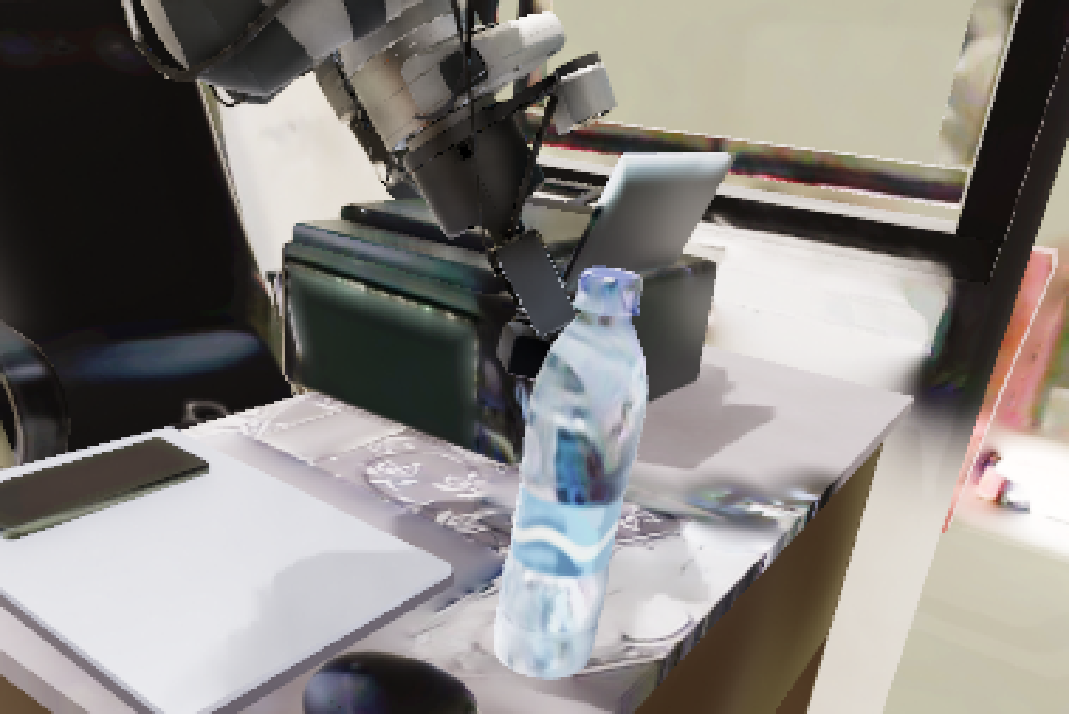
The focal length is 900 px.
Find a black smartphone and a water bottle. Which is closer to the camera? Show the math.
Black smartphone: pixel (71, 483), depth ≈ 63.8 cm
Water bottle: pixel (585, 416), depth ≈ 45.1 cm
Comparison: 45.1 < 63.8
Answer: water bottle
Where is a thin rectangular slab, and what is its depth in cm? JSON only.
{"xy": [111, 582], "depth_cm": 54.4}
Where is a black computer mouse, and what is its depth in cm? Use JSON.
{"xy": [379, 687], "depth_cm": 45.0}
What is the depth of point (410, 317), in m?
0.802
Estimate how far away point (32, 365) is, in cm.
108.0
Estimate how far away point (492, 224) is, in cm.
55.1
